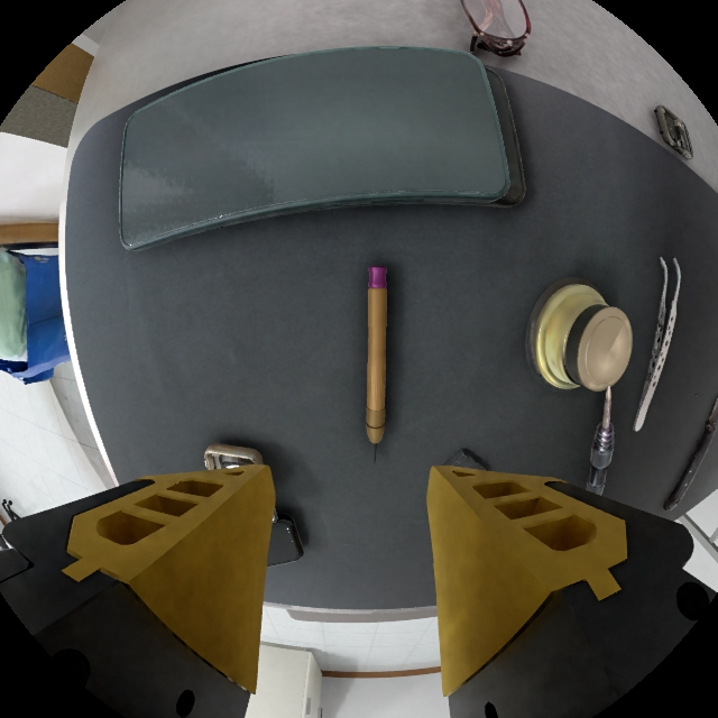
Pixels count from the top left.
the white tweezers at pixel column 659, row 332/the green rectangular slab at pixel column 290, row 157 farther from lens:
the white tweezers
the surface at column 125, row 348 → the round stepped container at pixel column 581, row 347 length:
232 millimetres
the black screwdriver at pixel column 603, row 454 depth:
118 millimetres
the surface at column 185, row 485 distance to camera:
55 millimetres
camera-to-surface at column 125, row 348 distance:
133 millimetres
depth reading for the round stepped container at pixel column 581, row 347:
100 millimetres
